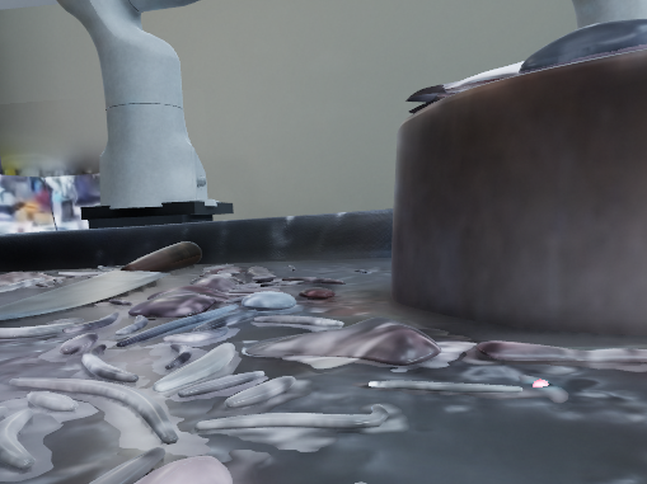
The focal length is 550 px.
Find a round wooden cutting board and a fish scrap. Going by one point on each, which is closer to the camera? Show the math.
Round wooden cutting board: at (520, 159), depth ≈ 21.8 cm
Fish scrap: at (59, 402), depth ≈ 14.6 cm
Compare the depths: 14.6 < 21.8
Closer: fish scrap
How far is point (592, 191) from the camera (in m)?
0.20
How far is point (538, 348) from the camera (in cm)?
17.6
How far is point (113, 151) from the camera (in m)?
0.77
